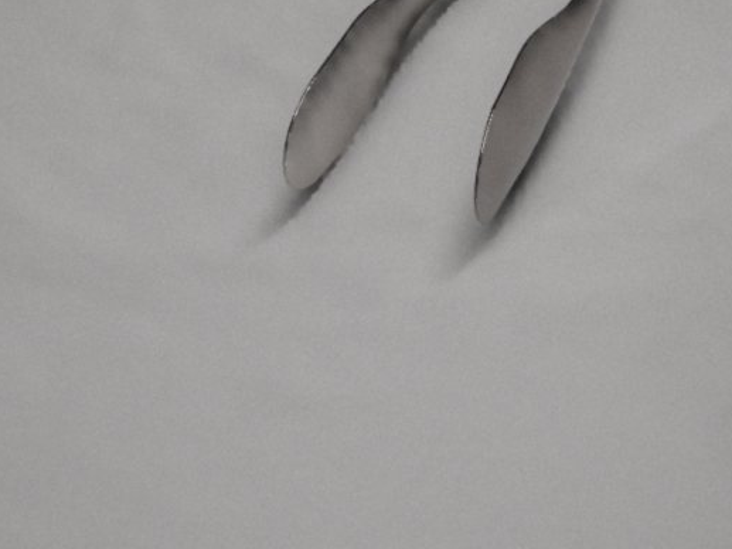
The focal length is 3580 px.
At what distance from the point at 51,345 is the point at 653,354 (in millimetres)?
148

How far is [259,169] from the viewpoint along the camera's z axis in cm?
94.4

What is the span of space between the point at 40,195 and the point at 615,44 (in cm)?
16.8

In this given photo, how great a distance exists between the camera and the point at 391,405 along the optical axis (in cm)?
86.1

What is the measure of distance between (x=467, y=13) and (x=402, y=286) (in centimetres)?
13.1

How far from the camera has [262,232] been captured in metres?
0.921

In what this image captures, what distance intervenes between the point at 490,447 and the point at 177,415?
76 mm

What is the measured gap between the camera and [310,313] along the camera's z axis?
892 millimetres

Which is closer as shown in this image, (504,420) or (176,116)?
(504,420)

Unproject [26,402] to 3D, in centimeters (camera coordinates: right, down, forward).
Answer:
(-8.2, 3.1, 86.6)

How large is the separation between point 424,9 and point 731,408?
0.604 ft

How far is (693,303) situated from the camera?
0.891 m

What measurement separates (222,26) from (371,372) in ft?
0.548

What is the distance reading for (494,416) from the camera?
85.6cm

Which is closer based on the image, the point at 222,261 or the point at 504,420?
the point at 504,420

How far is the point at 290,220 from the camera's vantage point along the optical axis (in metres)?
0.925

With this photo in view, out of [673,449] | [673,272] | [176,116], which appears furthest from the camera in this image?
[176,116]

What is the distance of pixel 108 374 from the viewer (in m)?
0.874

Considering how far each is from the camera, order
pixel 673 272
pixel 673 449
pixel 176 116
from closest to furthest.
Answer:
pixel 673 449
pixel 673 272
pixel 176 116

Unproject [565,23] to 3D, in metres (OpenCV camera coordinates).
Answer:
(0.053, -0.067, 0.949)

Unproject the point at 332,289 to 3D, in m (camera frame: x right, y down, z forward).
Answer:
(-0.009, 0.004, 0.900)

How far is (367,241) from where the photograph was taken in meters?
0.916

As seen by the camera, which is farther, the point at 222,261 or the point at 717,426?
the point at 222,261
